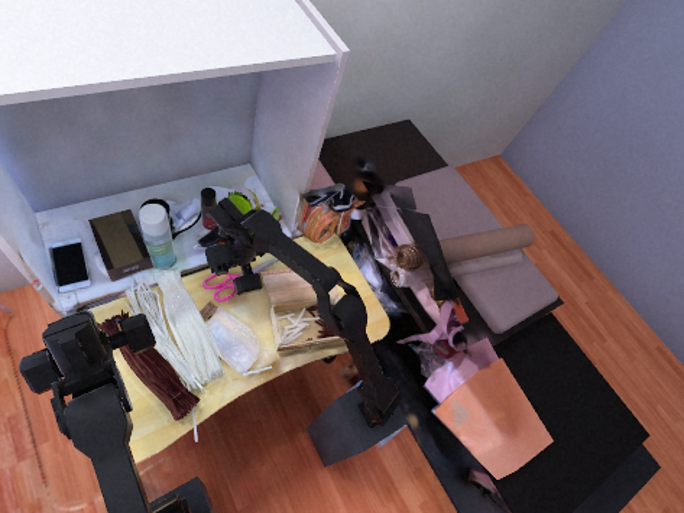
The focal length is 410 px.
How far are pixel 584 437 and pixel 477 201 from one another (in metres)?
0.79

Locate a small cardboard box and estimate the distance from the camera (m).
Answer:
[285,296], 1.110 m

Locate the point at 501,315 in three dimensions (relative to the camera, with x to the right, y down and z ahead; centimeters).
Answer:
(46.5, 17.3, 120.8)

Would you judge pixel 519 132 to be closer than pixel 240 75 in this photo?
No

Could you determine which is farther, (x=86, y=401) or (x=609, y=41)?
(x=609, y=41)

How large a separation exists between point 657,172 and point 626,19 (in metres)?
0.67

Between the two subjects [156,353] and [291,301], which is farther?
[291,301]

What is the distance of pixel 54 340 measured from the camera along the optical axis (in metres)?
0.52

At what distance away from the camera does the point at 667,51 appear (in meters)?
1.69

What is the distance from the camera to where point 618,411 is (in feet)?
4.22

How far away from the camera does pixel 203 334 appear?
99.7 cm

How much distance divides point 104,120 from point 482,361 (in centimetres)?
115.1

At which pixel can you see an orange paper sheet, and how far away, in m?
[509,444], 1.105 m

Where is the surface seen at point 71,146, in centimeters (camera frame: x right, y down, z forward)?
(-65.5, -26.7, 97.8)

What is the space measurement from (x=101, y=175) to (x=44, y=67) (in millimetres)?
580

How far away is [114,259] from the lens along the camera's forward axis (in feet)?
3.34

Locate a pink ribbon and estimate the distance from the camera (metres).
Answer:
(449, 311), 1.064 metres

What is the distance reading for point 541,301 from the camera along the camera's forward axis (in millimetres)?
1273

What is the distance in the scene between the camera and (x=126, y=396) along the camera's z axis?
534mm

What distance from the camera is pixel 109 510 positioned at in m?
0.47
